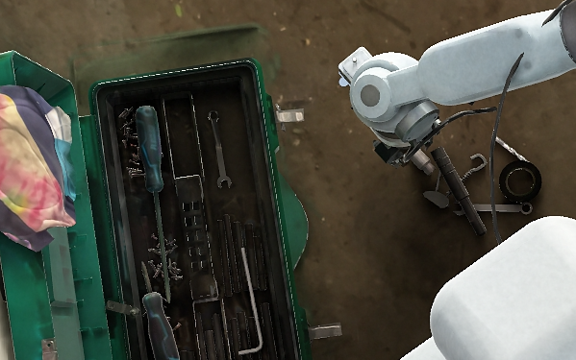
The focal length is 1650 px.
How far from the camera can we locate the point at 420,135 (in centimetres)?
197.7

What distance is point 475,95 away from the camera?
1.864 m

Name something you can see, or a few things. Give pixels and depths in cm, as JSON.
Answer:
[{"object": "long blue-grey screwdriver", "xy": [144, 135], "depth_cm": 216.7}, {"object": "short blue-grey screwdriver", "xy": [158, 335], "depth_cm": 212.6}, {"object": "tape roll", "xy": [516, 198], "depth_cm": 225.4}]

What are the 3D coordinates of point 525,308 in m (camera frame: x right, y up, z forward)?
(0.173, -0.094, 1.203)

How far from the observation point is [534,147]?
7.479 ft

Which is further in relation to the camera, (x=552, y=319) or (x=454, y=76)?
(x=454, y=76)

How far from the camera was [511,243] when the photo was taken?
1.257 meters

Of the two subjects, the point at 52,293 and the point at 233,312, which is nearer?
the point at 52,293

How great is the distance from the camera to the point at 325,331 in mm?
2152

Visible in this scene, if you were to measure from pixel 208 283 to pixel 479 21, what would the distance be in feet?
1.787

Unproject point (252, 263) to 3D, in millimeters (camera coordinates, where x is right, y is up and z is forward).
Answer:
(-47, -110, 2168)

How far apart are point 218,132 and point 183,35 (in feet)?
0.663

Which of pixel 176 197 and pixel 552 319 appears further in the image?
pixel 176 197

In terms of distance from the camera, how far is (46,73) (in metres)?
2.072

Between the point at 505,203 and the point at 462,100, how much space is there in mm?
428

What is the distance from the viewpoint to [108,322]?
212.3cm

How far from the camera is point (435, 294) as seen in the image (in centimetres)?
226.8

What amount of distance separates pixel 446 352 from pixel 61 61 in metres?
1.222
